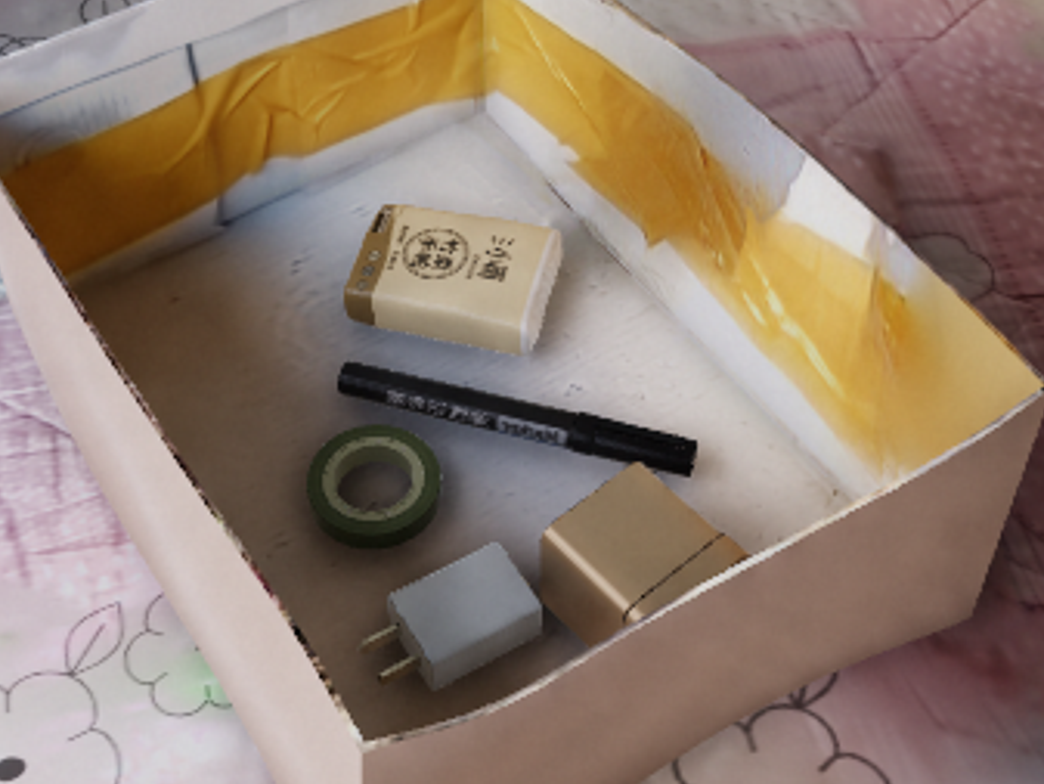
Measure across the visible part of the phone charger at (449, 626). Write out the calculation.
Actual span: about 3.3 cm
Edge pixels: (424, 578), (471, 668)
Span in pixels = sqrt((471 - 424)^2 + (668 - 578)^2) = 102 px
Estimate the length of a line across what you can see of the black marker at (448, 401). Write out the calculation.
Actual span: about 9.1 cm
Edge pixels: (337, 375), (573, 430)
Span in pixels = sqrt((573 - 337)^2 + (430 - 375)^2) = 242 px
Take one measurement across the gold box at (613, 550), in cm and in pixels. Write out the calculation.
Actual span: about 6.0 cm
Edge pixels: (548, 610), (674, 494)
Span in pixels = sqrt((674 - 548)^2 + (610 - 494)^2) = 171 px
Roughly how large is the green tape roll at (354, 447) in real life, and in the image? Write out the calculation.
Actual span: about 4.8 cm
Edge pixels: (307, 486), (443, 486)
Span in pixels = 443 - 307 = 136 px
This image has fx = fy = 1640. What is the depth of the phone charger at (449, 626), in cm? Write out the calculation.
Distance = focal length * actual span / span in pixels = 1640 * 3.3 / 102 = 53.1 cm
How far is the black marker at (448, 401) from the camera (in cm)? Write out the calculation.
Distance = focal length * actual span / span in pixels = 1640 * 9.1 / 242 = 61.7 cm
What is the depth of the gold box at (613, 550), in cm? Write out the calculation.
Distance = focal length * actual span / span in pixels = 1640 * 6.0 / 171 = 57.5 cm
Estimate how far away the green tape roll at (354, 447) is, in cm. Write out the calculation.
Distance = focal length * actual span / span in pixels = 1640 * 4.8 / 136 = 57.9 cm
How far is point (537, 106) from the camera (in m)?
0.69
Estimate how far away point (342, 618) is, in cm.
56.2
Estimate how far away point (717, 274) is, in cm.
61.6
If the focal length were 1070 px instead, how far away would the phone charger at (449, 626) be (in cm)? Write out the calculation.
Distance = focal length * actual span / span in pixels = 1070 * 3.3 / 102 = 34.6 cm
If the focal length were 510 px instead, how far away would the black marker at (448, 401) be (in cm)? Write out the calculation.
Distance = focal length * actual span / span in pixels = 510 * 9.1 / 242 = 19.2 cm
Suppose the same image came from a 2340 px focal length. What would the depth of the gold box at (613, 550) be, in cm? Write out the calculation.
Distance = focal length * actual span / span in pixels = 2340 * 6.0 / 171 = 82.1 cm
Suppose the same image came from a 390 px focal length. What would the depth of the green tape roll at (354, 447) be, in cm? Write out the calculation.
Distance = focal length * actual span / span in pixels = 390 * 4.8 / 136 = 13.8 cm
